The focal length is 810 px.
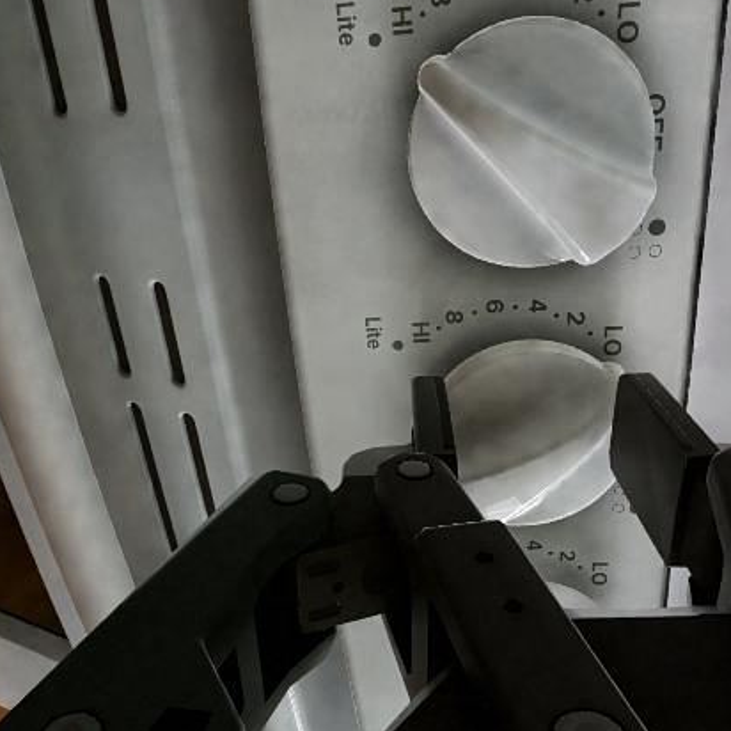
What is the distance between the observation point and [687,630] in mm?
93

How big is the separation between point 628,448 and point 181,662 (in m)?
0.103

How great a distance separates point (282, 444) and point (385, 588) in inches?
5.85

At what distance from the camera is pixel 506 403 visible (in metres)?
0.194

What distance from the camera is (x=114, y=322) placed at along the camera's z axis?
0.252 meters

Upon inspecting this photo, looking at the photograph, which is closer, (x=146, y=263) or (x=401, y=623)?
(x=401, y=623)

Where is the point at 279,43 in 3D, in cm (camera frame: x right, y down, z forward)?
(-1.9, -7.0, 17.9)

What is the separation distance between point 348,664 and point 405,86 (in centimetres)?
17.1

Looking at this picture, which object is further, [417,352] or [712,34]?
[417,352]

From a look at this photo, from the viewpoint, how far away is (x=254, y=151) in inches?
9.33

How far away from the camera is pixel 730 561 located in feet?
0.343

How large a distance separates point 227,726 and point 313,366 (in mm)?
138

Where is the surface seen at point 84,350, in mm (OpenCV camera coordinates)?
(-91, -5, 262)

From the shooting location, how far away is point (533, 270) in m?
0.195

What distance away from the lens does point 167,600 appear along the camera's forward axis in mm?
94

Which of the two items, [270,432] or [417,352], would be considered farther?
[270,432]

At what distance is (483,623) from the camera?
0.274ft
